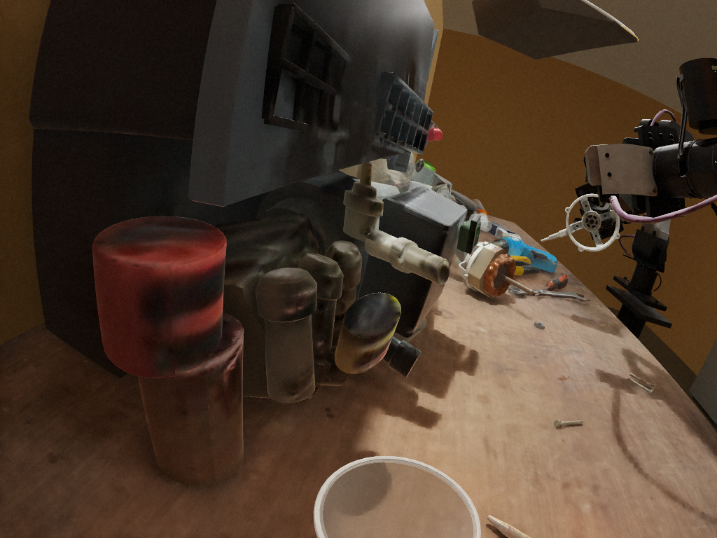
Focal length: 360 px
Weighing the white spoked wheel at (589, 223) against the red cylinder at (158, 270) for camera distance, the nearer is the red cylinder.
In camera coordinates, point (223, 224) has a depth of 24 cm.
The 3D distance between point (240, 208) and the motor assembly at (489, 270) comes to 36 cm.
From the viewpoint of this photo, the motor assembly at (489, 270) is 52 cm away.
